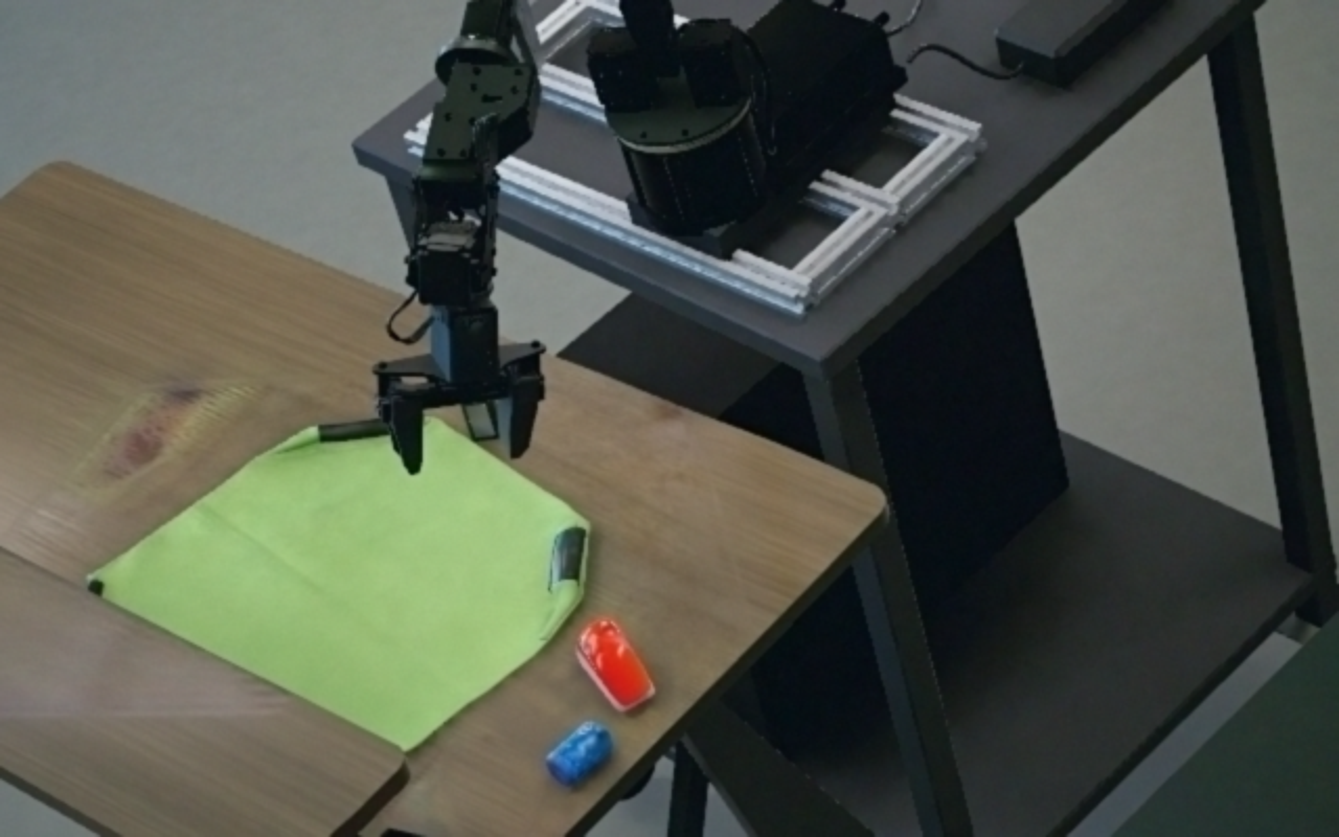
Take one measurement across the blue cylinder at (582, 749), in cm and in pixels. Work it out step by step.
Physical size: about 4.0 cm
Endpoints: (554, 775), (606, 729)
Size in pixels = sqrt((606 - 554)^2 + (775 - 729)^2) = 69 px
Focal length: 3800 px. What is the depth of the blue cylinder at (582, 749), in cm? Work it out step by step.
Depth = focal length * physical size / size in pixels = 3800 * 4.0 / 69 = 220.3 cm
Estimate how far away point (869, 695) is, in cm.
299.6
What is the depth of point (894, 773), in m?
2.93
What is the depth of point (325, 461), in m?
2.45
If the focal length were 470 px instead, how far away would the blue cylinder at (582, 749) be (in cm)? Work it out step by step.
Depth = focal length * physical size / size in pixels = 470 * 4.0 / 69 = 27.2 cm
